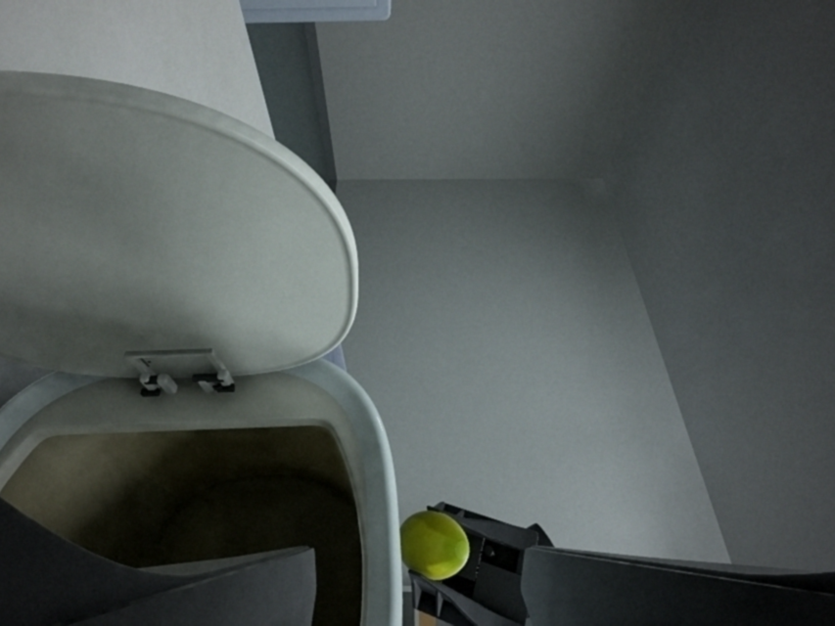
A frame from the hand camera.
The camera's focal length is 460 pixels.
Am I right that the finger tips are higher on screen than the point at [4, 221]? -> Nope
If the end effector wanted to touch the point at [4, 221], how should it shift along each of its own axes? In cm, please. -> 8 centimetres left; 7 centimetres up; 1 centimetre forward
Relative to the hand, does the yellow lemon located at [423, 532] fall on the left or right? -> Right
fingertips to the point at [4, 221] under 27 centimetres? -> Yep
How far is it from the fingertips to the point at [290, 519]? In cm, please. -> 16 centimetres
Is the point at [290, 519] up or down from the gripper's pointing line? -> Down
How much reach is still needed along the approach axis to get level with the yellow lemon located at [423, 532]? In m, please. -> 0.24 metres
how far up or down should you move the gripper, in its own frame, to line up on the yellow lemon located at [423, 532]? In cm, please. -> 22 centimetres down
